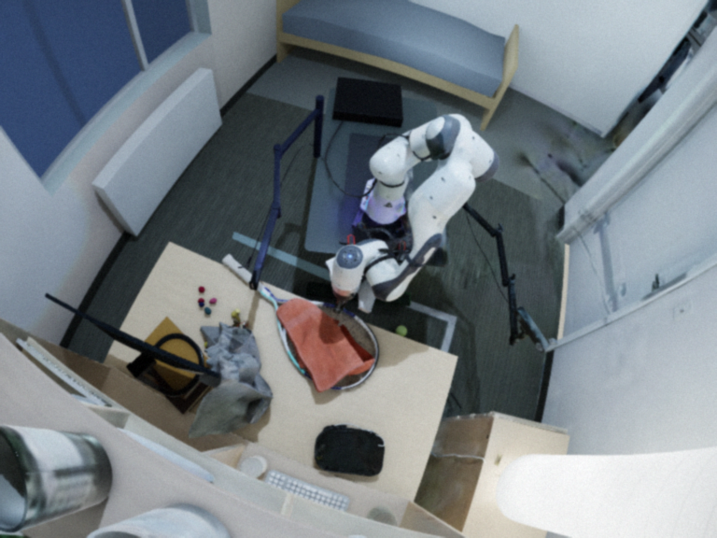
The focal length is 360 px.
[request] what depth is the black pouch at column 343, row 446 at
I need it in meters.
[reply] Approximately 1.0m.
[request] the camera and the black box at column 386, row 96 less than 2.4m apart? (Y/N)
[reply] Y.
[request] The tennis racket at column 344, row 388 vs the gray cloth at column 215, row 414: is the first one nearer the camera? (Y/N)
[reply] N.
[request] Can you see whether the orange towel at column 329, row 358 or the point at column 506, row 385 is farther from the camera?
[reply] The point at column 506, row 385.
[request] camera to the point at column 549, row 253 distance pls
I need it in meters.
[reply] Approximately 2.5m.
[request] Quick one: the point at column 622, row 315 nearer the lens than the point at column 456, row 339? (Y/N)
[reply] Y.
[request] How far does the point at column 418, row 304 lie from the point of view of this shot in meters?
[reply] Approximately 2.2m.
